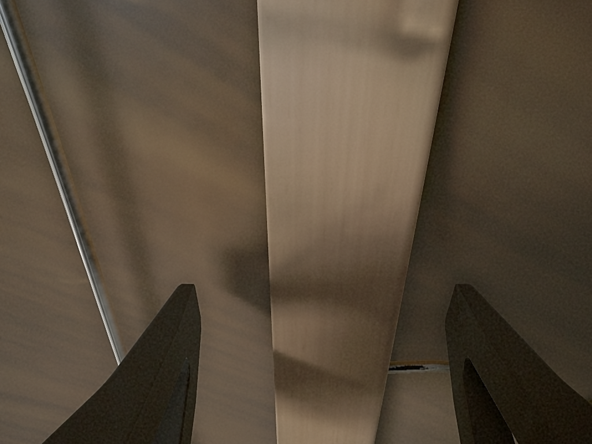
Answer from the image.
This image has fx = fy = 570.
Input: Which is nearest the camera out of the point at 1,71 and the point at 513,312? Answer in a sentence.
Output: Looking at the point at 1,71 and the point at 513,312, the camera sits closer to the point at 1,71.
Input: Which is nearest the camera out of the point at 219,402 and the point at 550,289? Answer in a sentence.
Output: Looking at the point at 219,402 and the point at 550,289, the camera sits closer to the point at 550,289.
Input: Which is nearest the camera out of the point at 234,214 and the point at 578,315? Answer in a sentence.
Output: Looking at the point at 234,214 and the point at 578,315, the camera sits closer to the point at 234,214.
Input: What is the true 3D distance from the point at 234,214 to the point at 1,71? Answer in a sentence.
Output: The distance separating the point at 234,214 and the point at 1,71 is roughly 2.0 in.
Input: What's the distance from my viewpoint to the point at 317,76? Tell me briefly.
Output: The depth at the point at 317,76 is 3.3 in.
